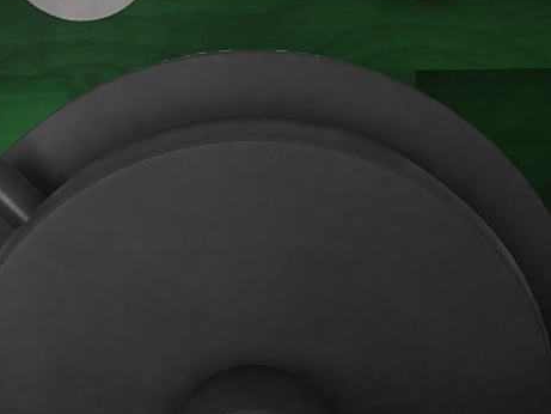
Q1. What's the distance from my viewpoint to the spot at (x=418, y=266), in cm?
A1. 8.1 cm

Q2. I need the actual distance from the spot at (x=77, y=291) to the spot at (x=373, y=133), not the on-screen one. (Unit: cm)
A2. 3.6 cm

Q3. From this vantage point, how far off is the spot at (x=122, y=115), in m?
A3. 0.087 m

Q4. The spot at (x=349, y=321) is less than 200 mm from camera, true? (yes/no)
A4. Yes

